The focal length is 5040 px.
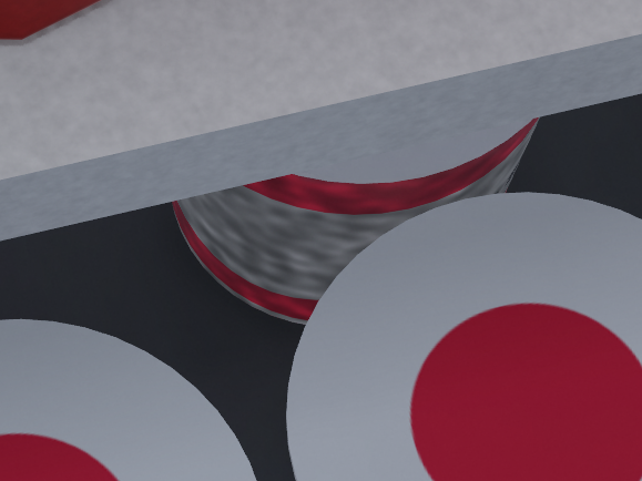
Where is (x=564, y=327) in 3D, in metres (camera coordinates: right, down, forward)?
(0.052, 0.018, 1.065)

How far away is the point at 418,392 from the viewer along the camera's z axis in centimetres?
105.7

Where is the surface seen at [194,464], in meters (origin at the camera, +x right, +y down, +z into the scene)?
(-0.026, 0.047, 1.048)

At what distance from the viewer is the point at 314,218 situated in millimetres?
1110

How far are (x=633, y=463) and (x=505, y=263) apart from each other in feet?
0.172

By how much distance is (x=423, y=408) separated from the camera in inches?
41.57

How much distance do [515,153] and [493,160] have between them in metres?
0.016

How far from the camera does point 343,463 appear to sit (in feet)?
3.444

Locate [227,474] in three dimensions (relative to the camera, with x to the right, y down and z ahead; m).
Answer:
(-0.019, 0.049, 1.048)

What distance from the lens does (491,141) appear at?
1.082m

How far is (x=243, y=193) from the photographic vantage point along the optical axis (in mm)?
1111

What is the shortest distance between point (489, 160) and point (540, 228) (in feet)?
0.103

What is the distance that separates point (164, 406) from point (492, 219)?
8.2 cm

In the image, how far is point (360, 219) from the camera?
110.8 centimetres

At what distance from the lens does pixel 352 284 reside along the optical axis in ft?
3.500

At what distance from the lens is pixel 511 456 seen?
1052 mm

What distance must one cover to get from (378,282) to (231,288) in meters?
0.119

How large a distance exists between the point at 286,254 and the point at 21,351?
99 millimetres
